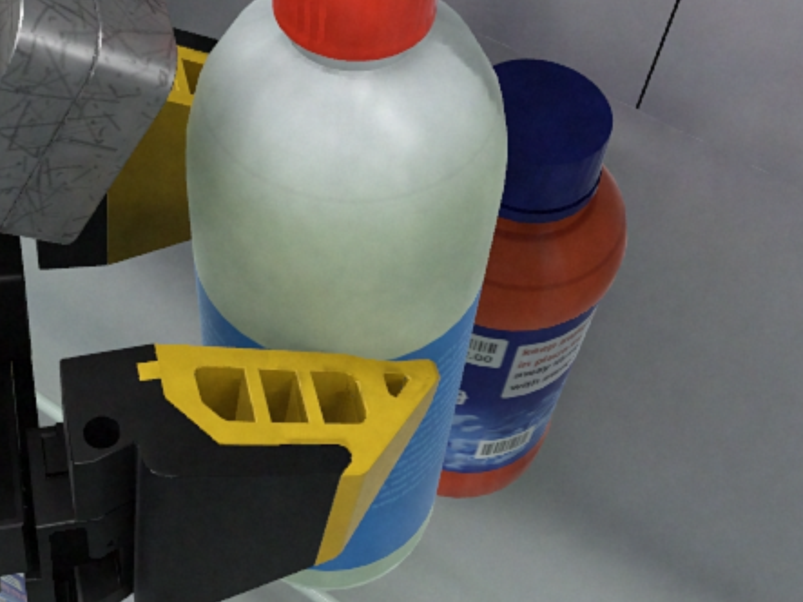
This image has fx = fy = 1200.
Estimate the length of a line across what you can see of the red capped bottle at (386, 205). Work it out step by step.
Real size ≈ 5.6 cm
Edges: (188, 205), (500, 205)
Apparent size = 500 - 188 = 312 px
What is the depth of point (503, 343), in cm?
35.4
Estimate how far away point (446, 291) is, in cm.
21.9
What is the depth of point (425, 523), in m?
0.31
